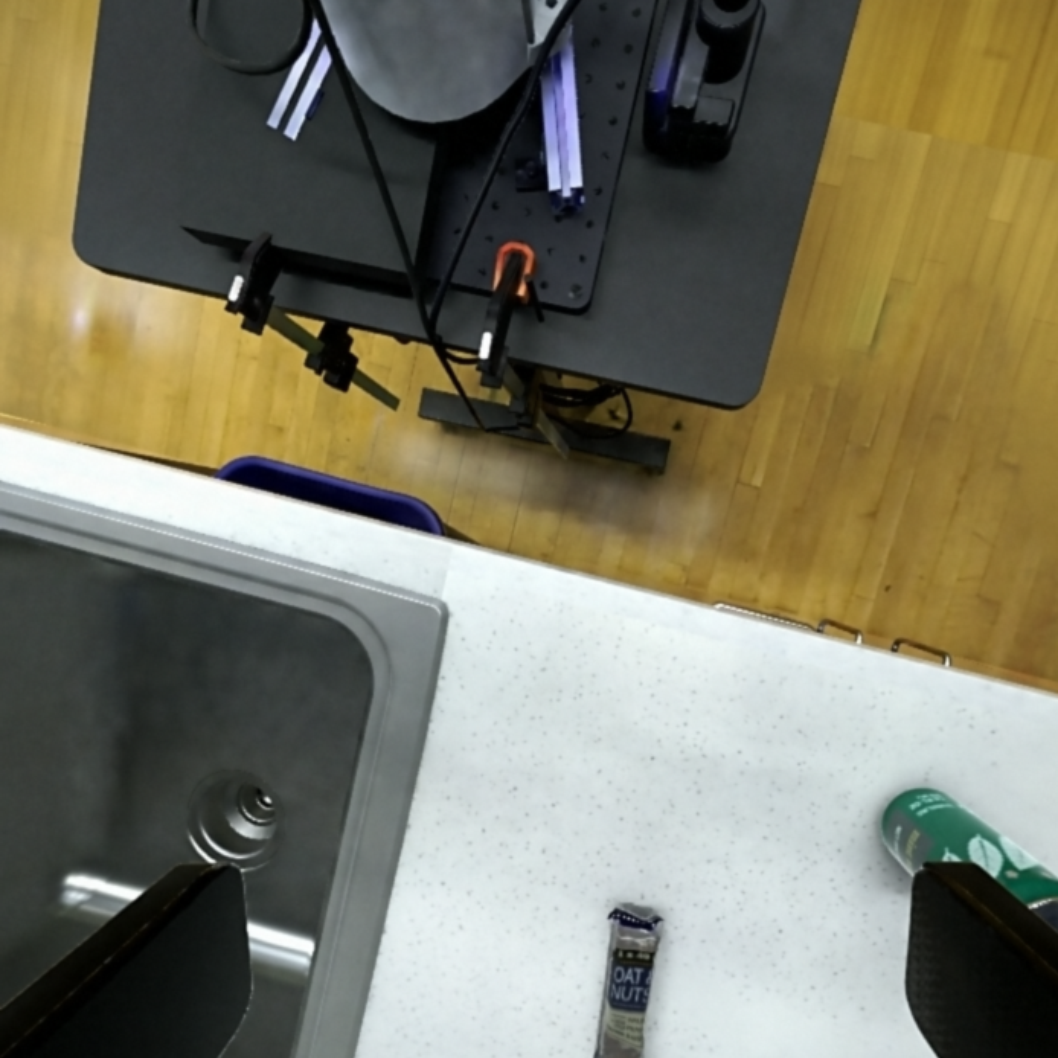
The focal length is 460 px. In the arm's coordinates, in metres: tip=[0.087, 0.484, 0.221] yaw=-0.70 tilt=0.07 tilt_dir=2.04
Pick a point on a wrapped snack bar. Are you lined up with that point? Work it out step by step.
Wrapped snack bar: at (625, 988)
Spot straight below the gripper: (606, 613)
Gap right in the picture ~ 0.016 m
Gap up in the picture ~ -0.268 m
Picture right, in the arm's axes = (cos(yaw), sin(yaw)) = (cos(-0.70), sin(-0.70)) = (0.765, -0.644)
Picture up, in the arm's axes = (-sin(yaw), cos(yaw)) = (0.644, 0.765)
Move = gap right * picture right + gap up * picture up = 0.016 * (0.765, -0.644) + (-0.268) * (0.644, 0.765) = (-0.160, -0.215) m
Goal = tip + move = (0.087, 0.484) + (-0.160, -0.215) = (-0.073, 0.269) m
Length of the move = sqrt((-0.160)**2 + (-0.215)**2) = 0.268 m
Lined up (within 0.02 m)? 0.268 >= 0.02, so no
